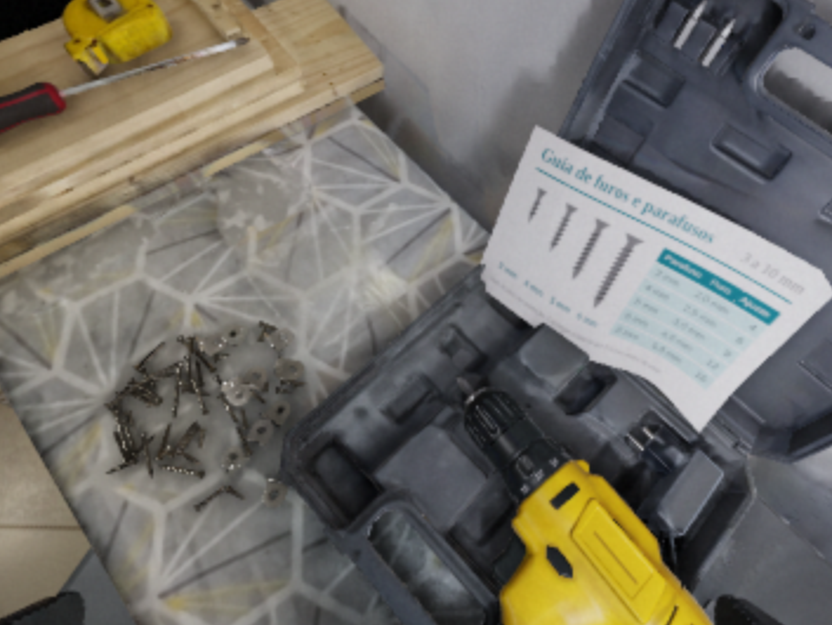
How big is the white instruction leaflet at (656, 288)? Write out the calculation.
True size ≈ 20.3 cm
Edges: (505, 198), (768, 356)
Size in the image = sqrt((768 - 505)^2 + (356 - 198)^2) = 307 px
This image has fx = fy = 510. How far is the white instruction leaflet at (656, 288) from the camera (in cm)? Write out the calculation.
Distance = focal length * true size / size in the image = 510 * 20.3 / 307 = 33.7 cm
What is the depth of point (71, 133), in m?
0.38
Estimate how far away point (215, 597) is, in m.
0.33
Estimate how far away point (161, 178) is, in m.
0.44
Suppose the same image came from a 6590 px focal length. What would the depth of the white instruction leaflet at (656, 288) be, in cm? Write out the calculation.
Distance = focal length * true size / size in the image = 6590 * 20.3 / 307 = 435.8 cm
